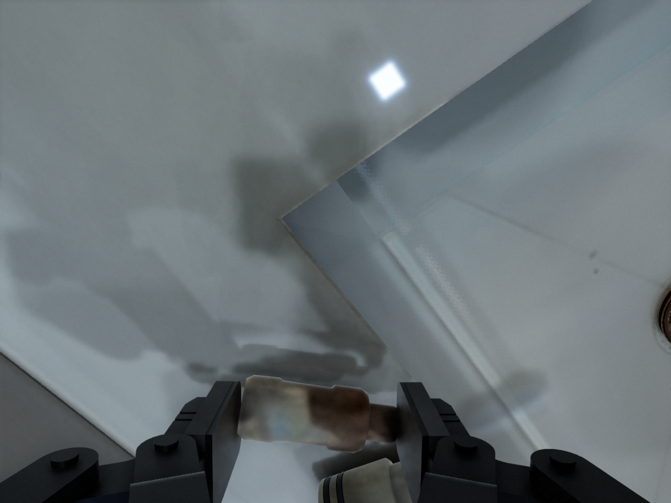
(1) From the camera's point of view, is the small cylinder at (344, 421) more than 200 millimeters away?
Solution: No.
(2) Give the depth of pixel (101, 26) relative to the camera. Answer in mm. Just the number.
Solution: 119
(3) Depth comparison between pixel (231, 229) and pixel (113, 37): which is farther?
Solution: pixel (231, 229)
